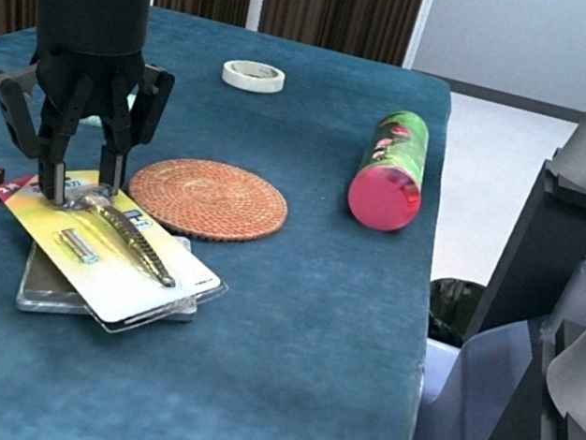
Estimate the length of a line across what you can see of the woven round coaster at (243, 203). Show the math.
True span ≈ 15.7 cm
Opposite edges: (128, 187), (286, 213)
Apparent span = √((286 - 128)² + (213 - 187)²) = 160 px
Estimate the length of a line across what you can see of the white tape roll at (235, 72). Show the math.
True span ≈ 9.8 cm
Opposite edges: (222, 70), (283, 82)
Apparent span = √((283 - 222)² + (82 - 70)²) = 62 px
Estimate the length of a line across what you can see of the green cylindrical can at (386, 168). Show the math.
True span ≈ 6.7 cm
Opposite edges: (362, 160), (422, 180)
Apparent span = √((422 - 362)² + (180 - 160)²) = 63 px
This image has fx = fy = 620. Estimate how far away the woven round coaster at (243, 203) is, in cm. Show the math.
Distance from the camera = focal length × true span / apparent span = 620 × 15.7 / 160 = 60.8 cm
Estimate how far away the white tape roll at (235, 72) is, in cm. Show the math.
Distance from the camera = focal length × true span / apparent span = 620 × 9.8 / 62 = 98.0 cm
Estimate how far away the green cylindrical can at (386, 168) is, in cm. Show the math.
Distance from the camera = focal length × true span / apparent span = 620 × 6.7 / 63 = 65.9 cm
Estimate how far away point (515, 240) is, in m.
0.908
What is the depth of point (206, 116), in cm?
83.0
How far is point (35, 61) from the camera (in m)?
0.420
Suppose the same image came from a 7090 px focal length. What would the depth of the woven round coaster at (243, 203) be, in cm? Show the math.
Distance from the camera = focal length × true span / apparent span = 7090 × 15.7 / 160 = 695.7 cm
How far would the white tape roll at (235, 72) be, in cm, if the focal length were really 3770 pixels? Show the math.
Distance from the camera = focal length × true span / apparent span = 3770 × 9.8 / 62 = 595.9 cm
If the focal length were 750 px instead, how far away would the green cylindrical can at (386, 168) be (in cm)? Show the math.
Distance from the camera = focal length × true span / apparent span = 750 × 6.7 / 63 = 79.8 cm
